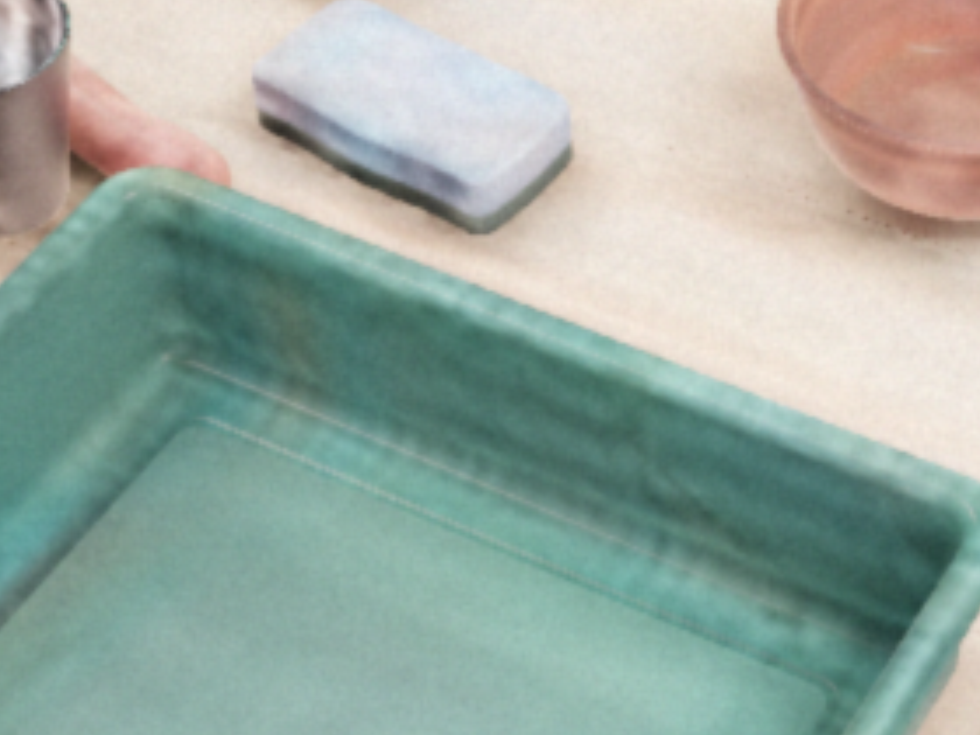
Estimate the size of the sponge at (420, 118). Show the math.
Actual size ≈ 11.7 cm
Opposite edges: (273, 49), (552, 181)
Apparent size = √((552 − 273)² + (181 − 49)²) = 309 px
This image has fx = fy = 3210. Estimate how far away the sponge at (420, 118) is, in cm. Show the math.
Distance = focal length × actual size ÷ apparent size = 3210 × 11.7 ÷ 309 = 121.5 cm
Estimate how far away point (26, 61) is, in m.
1.144
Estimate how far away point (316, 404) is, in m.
1.074
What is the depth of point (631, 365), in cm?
99.5
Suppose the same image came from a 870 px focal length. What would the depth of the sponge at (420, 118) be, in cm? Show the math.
Distance = focal length × actual size ÷ apparent size = 870 × 11.7 ÷ 309 = 32.9 cm
